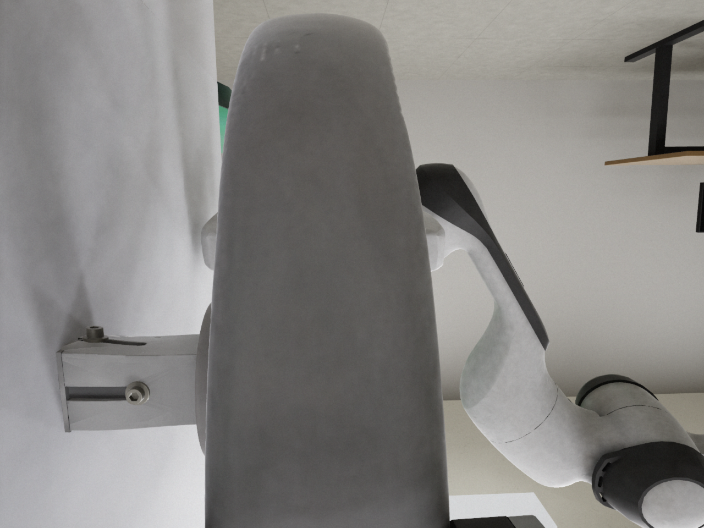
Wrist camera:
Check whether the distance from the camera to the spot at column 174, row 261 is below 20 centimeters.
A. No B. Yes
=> A.
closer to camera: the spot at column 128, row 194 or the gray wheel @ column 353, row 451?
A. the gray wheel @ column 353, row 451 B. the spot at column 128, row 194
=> A.
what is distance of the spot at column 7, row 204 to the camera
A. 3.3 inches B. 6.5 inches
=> B.
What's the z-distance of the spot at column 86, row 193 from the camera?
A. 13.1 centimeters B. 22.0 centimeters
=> B.
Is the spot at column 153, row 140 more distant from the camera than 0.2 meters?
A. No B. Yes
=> B.
